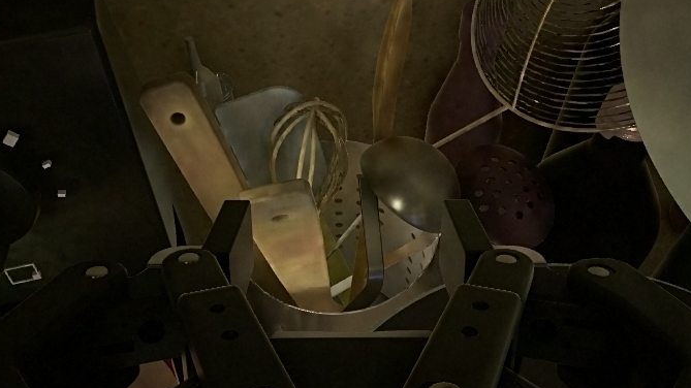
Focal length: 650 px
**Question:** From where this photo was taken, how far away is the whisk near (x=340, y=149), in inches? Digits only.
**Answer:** 13.8

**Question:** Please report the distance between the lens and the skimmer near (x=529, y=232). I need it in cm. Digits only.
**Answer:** 34.6

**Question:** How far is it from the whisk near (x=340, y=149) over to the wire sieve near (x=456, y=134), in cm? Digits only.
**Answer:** 6.6

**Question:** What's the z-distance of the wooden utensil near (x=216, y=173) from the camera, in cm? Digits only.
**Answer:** 31.7

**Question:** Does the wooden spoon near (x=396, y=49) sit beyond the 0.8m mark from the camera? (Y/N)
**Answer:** N

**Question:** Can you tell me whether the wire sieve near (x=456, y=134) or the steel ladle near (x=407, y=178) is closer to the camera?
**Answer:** steel ladle

